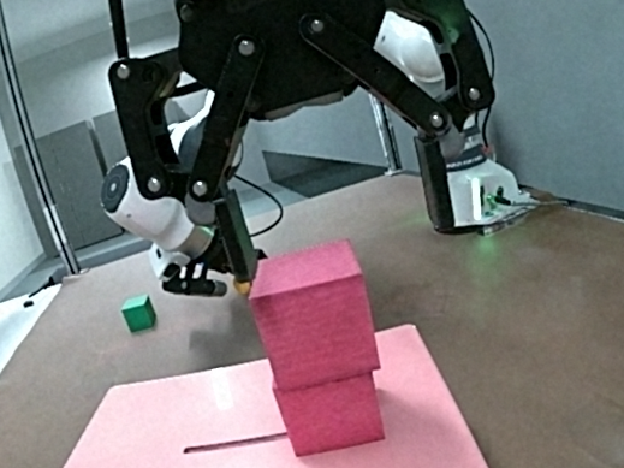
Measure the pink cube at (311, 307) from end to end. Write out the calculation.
Physical size ~ 8.2 cm
Opposite edges: (297, 250), (329, 381)
Apparent size = sqrt((329 - 297)**2 + (381 - 250)**2) = 135 px
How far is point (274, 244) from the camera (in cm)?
109.7
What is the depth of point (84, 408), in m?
0.570
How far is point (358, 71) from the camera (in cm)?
14.7
